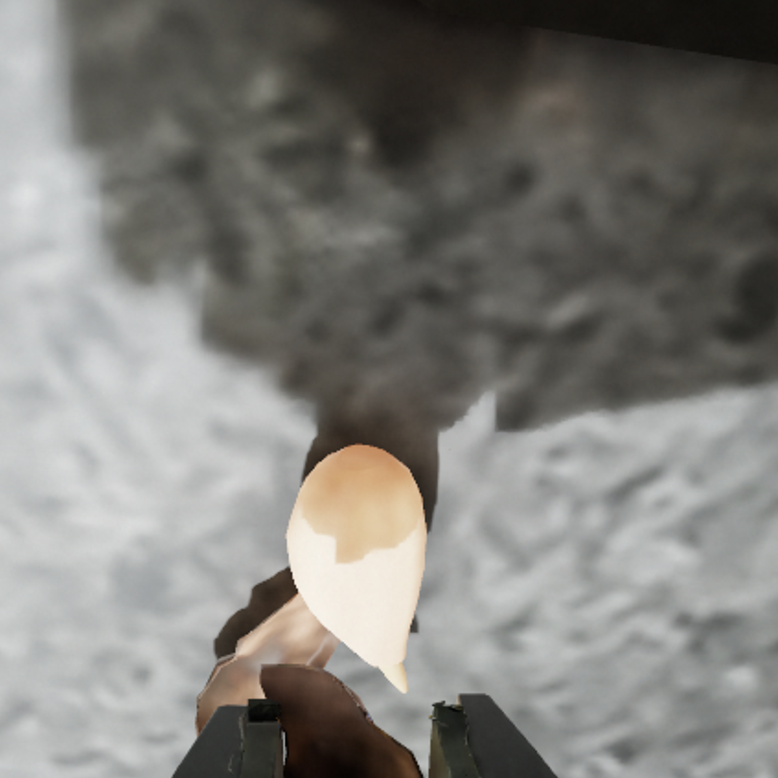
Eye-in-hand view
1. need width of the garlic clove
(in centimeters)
1.4
